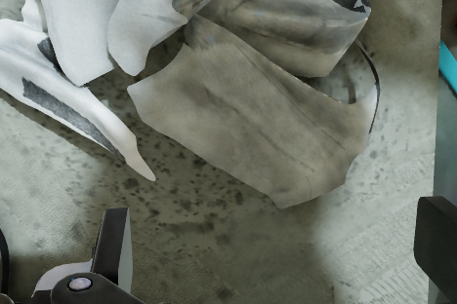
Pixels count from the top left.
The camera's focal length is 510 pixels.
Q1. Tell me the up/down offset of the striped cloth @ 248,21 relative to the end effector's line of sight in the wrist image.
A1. Up 2.1in.

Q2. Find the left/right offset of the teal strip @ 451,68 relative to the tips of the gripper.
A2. Right 8.8in.

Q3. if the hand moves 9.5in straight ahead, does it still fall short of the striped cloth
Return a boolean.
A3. False

